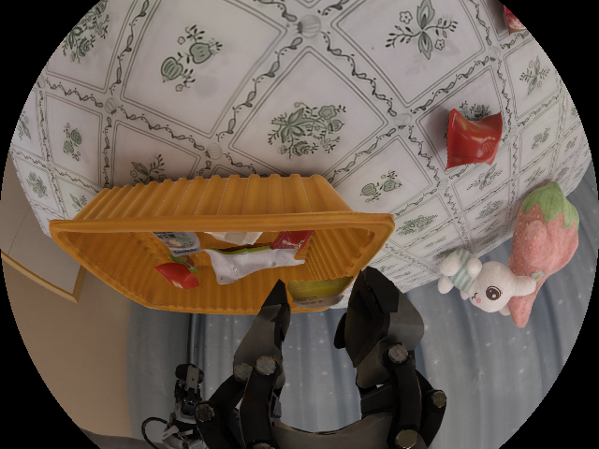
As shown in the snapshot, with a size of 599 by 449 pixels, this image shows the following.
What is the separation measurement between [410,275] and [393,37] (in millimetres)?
422

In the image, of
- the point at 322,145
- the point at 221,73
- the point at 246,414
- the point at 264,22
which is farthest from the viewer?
the point at 322,145

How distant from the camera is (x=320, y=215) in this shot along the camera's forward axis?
9.7 centimetres

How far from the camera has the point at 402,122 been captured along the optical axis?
4.73 inches

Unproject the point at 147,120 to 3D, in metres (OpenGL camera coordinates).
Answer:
(-0.100, 0.069, -0.098)

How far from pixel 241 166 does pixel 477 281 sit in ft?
1.277

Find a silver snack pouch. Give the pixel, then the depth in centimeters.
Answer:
(254, 254), 21.9 centimeters

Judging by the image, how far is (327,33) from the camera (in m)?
0.074

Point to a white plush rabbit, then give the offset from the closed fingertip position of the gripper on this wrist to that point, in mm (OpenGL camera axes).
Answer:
(470, 279), offset (289, -59, -152)

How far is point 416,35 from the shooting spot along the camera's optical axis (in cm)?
6.8

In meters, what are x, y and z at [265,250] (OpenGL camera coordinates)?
(-0.037, -0.028, -0.218)

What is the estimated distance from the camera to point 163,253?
0.231 metres

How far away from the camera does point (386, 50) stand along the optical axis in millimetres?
80

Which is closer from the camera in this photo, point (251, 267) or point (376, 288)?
point (376, 288)

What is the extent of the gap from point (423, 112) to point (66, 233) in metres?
0.303

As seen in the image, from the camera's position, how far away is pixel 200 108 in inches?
4.03

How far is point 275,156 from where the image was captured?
0.140 meters

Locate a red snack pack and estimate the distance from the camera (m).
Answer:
(475, 143), 0.098 m

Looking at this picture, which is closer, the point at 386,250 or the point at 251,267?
the point at 251,267

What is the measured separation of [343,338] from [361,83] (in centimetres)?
15.4
